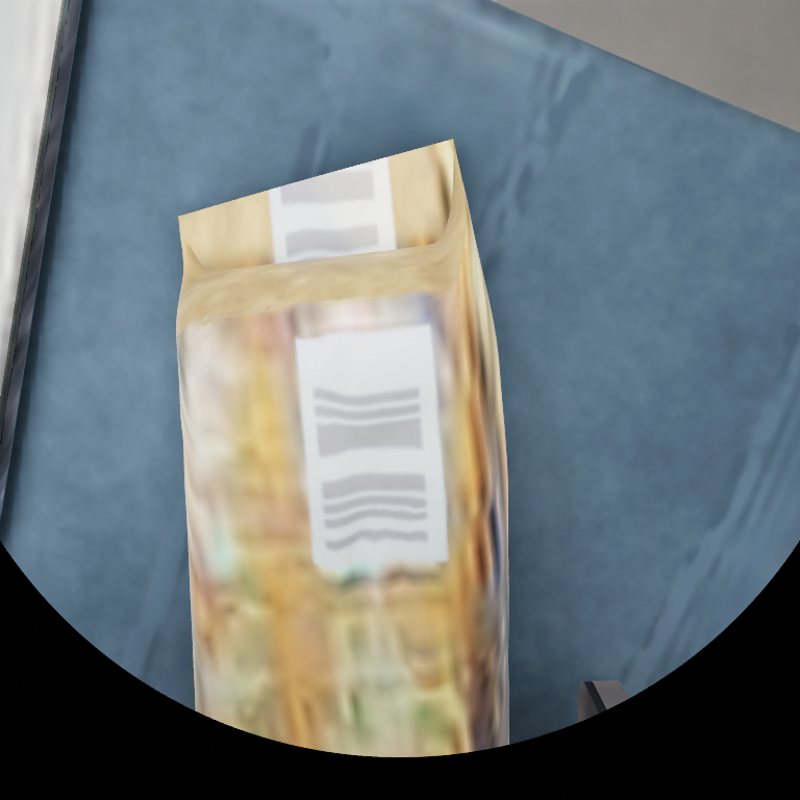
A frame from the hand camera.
**Question:** right of the claw: the spot at (21, 222)? True or false?
**Answer:** false

**Question:** right of the claw: the spot at (36, 256)? True or false?
**Answer:** false

**Question:** After going 1 centimeter forward, am I still short of the spot at (36, 256)? True or false?
**Answer:** true

**Question:** how should u move the fingers to reach the spot at (389, 167) (side, height, depth)
**Answer:** right by 0.7 centimeters, up by 10.7 centimeters, forward by 2.1 centimeters

**Question:** So how far away from us is the spot at (21, 222) in this picture?
**Answer:** 16.9 centimeters

